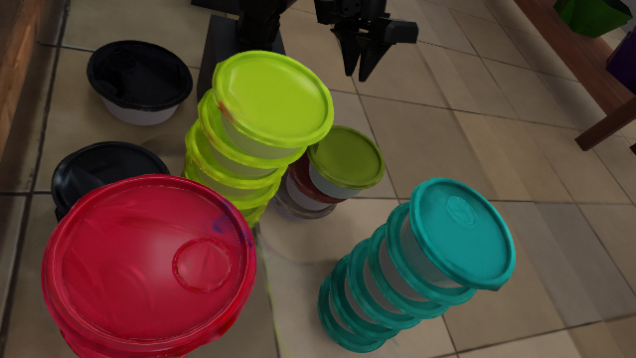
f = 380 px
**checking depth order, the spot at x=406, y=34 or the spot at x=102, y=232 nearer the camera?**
The spot at x=102, y=232.

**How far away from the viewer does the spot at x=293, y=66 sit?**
475mm.

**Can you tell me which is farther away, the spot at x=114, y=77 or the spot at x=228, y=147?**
The spot at x=114, y=77.

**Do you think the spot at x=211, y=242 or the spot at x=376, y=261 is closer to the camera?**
The spot at x=211, y=242.

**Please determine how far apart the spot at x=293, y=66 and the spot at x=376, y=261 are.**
277mm.

